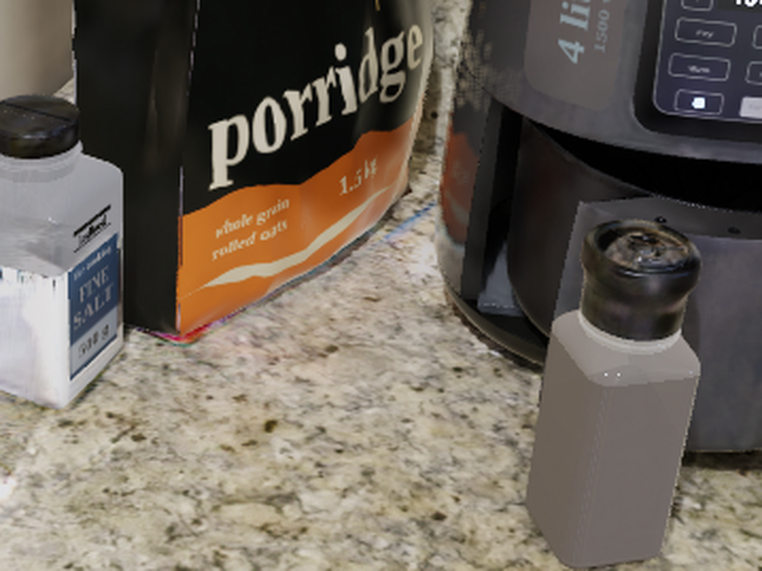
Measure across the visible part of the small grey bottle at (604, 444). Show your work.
Real size ≈ 7.2 cm
Opposite edges: (535, 431), (680, 459)
Size in pixels = √((680 − 535)² + (459 − 431)²) = 148 px
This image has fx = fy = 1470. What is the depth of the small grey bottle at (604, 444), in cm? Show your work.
Depth = focal length × real size ÷ size in pixels = 1470 × 7.2 ÷ 148 = 71.5 cm
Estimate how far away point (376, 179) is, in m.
1.008
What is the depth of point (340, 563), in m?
0.739
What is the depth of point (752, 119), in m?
0.763
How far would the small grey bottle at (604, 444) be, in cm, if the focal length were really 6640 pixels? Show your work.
Depth = focal length × real size ÷ size in pixels = 6640 × 7.2 ÷ 148 = 323.0 cm
